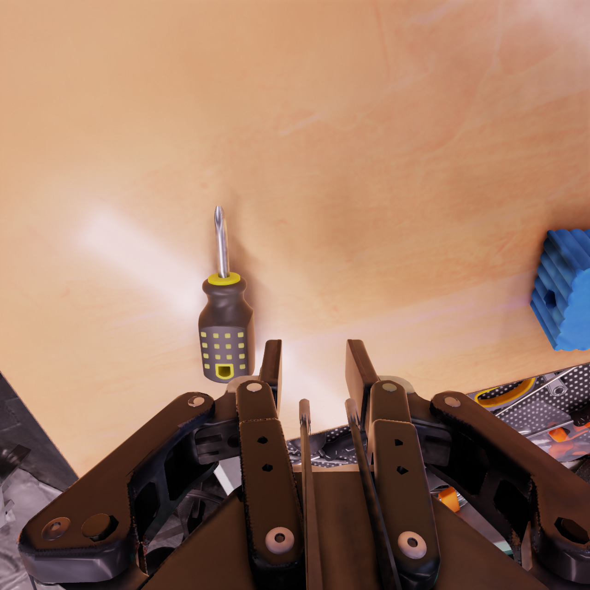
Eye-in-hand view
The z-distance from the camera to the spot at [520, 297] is 218 mm.
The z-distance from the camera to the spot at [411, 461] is 90 mm.
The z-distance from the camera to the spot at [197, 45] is 172 mm.
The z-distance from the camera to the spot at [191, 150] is 189 mm.
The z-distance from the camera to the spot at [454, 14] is 167 mm.
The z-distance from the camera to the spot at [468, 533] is 80 mm.
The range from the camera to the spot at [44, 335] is 230 mm.
